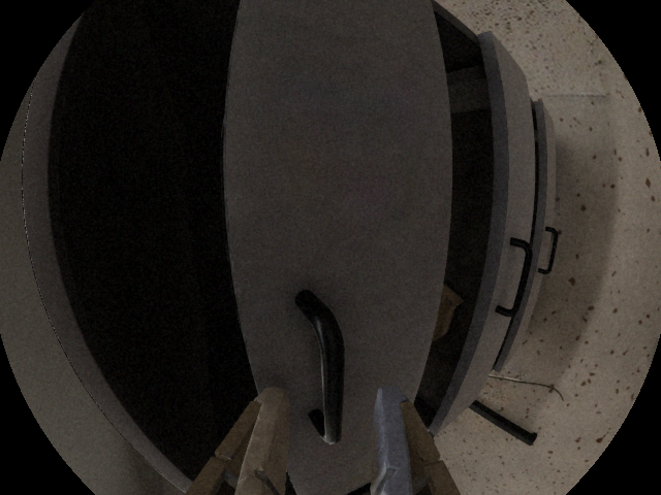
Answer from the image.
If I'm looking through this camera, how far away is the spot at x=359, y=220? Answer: 0.10 m
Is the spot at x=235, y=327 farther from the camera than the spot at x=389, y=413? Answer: yes
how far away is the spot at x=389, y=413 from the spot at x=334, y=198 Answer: 0.09 m
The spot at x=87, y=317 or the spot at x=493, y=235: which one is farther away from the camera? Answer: the spot at x=493, y=235
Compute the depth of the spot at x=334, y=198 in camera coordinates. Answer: 0.10 m
